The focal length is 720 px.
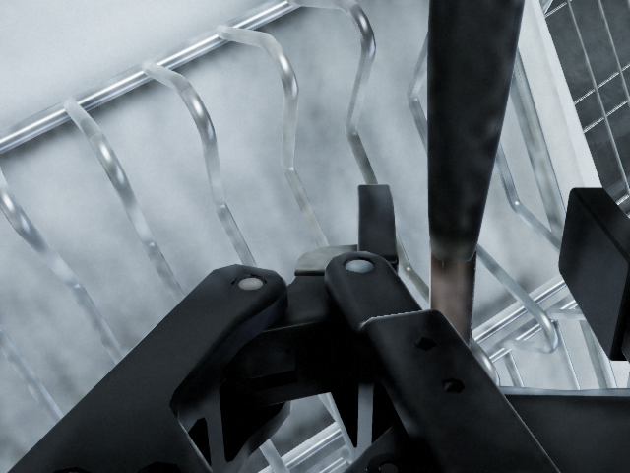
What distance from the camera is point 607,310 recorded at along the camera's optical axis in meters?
0.14

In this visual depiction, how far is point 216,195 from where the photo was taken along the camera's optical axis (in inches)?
8.05

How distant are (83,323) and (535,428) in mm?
175

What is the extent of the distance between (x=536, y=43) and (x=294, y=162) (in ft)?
0.35

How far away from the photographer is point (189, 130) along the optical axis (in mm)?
231

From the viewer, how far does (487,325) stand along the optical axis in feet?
0.88

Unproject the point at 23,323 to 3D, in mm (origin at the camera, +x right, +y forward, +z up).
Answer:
(-91, 225, -27)

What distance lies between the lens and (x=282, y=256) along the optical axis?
0.833 ft

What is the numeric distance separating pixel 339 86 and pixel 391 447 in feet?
0.59

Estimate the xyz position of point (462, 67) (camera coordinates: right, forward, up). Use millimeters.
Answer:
(36, 178, 42)

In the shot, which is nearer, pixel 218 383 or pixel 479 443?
pixel 479 443

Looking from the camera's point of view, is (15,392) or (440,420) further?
(15,392)

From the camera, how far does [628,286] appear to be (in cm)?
13.0

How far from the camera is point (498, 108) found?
18.4 cm

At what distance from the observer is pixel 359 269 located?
0.12 meters

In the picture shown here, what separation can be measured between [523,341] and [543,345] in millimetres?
15
